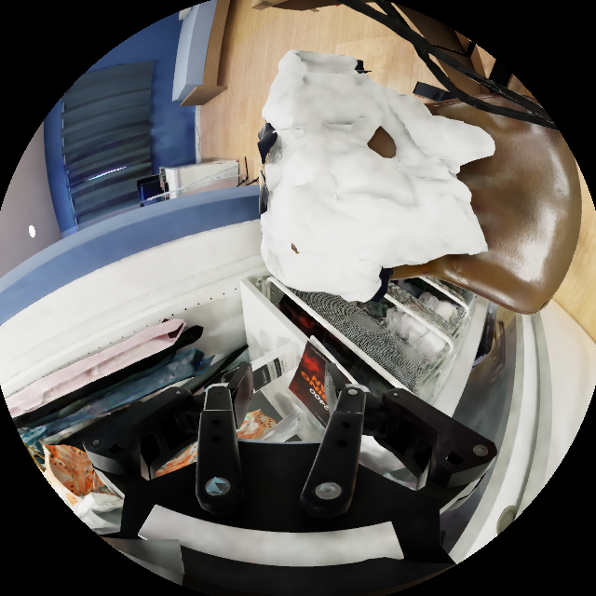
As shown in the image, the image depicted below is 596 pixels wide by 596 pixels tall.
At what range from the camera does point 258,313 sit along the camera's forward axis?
0.458 m

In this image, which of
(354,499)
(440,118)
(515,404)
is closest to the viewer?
(354,499)

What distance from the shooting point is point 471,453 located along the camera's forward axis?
1.44 inches

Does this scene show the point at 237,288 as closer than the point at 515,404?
No

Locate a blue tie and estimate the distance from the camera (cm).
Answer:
(182, 368), 41.1 cm

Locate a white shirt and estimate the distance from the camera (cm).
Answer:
(383, 211), 35.5 cm

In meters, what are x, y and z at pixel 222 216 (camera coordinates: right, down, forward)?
(-0.155, -0.166, 0.397)

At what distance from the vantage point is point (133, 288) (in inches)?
13.21

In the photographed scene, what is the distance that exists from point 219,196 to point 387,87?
3.463 ft

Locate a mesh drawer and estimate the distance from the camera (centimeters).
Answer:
(398,384), 29.5 centimeters

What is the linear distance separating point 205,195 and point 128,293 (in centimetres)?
27.2

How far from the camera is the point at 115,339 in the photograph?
32.1 cm

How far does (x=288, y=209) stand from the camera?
32.8cm

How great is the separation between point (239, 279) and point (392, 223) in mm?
351

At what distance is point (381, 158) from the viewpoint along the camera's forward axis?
33.4 centimetres

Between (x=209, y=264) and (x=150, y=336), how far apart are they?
19.8 centimetres

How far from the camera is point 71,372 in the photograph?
0.218 m

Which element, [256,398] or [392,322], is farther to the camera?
[256,398]

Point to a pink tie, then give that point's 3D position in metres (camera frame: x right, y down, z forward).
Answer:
(115, 358), at (-0.338, 0.113, 0.284)

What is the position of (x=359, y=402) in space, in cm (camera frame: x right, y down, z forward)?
(2.5, 4.3, 7.8)

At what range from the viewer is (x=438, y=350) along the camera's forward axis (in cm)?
40.3
